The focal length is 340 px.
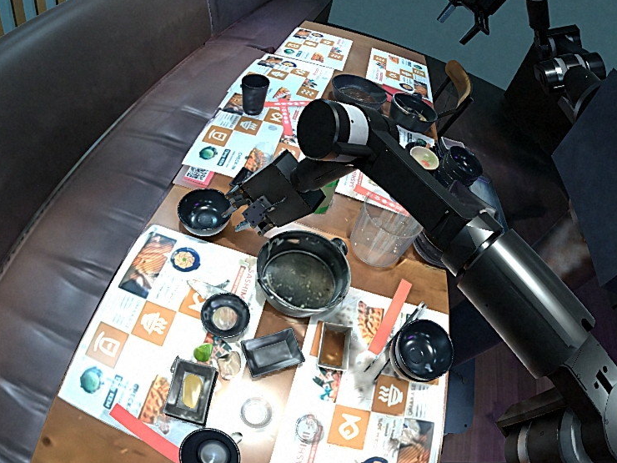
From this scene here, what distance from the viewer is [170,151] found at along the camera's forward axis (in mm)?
1203

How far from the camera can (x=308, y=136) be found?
315 millimetres

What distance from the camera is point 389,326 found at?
2.105 feet

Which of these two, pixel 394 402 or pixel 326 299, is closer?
pixel 394 402

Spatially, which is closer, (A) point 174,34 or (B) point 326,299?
(B) point 326,299

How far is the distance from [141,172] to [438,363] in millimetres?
1112

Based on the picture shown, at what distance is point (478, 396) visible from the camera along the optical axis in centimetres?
134.2

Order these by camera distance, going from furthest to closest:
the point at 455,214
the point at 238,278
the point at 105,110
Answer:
1. the point at 105,110
2. the point at 238,278
3. the point at 455,214

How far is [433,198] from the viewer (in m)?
0.266

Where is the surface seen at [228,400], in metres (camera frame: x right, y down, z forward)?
(-0.131, 0.282, 0.499)

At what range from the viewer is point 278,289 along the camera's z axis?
637 mm

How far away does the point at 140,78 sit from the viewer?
129.6cm

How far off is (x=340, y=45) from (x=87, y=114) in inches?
46.26

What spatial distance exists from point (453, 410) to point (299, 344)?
835mm

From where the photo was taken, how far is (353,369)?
574 mm

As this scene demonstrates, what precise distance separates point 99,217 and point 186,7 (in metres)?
1.285

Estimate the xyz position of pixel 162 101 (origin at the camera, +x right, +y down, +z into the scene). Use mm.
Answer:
(-691, -612, 1399)
